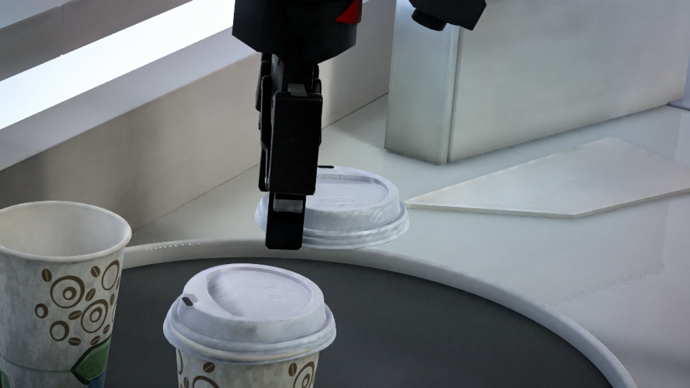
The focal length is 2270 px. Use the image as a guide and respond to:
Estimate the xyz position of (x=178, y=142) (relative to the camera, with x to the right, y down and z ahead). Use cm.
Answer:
(-12.6, -3.9, 172.5)

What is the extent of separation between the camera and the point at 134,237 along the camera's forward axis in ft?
5.544

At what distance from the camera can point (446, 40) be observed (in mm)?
1829

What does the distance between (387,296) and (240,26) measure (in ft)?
1.026

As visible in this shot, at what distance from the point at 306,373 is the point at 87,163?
424 mm

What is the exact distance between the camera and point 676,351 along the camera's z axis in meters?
1.572

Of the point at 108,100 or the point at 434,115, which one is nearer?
the point at 108,100

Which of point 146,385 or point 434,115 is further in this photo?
point 434,115

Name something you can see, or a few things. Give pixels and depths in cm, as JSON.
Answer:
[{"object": "flat beige slab", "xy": [574, 192], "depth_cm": 182.3}]

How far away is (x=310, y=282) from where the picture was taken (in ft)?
4.166

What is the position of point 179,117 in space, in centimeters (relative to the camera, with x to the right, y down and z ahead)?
(-12.5, -5.8, 171.7)

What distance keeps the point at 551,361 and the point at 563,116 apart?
0.498m

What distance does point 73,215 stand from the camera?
139.6 centimetres

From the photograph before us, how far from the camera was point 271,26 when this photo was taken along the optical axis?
4.255 feet

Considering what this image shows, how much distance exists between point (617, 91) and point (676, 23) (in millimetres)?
86

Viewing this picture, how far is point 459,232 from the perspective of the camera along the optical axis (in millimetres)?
1742

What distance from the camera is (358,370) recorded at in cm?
145.9
